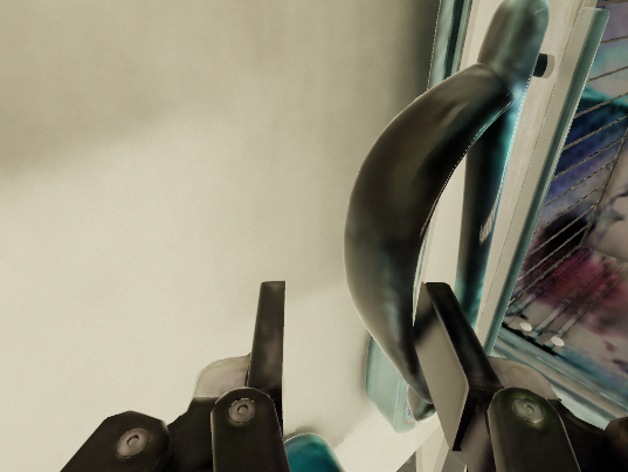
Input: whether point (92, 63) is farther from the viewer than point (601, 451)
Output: yes
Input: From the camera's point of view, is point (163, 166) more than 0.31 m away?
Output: no
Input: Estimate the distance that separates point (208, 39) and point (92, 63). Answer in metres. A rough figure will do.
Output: Somewhere around 0.05 m.
